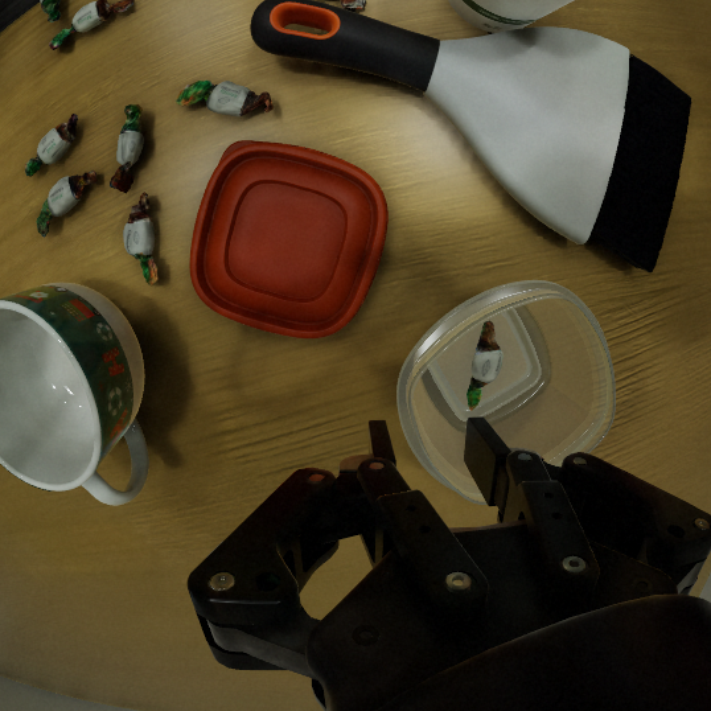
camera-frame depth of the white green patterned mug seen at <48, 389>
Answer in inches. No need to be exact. 10
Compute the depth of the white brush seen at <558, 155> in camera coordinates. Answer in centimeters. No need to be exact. 20
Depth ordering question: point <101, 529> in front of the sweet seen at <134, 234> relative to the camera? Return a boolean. false
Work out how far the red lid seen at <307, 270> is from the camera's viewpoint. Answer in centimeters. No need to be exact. 24
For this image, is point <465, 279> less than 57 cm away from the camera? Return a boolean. true
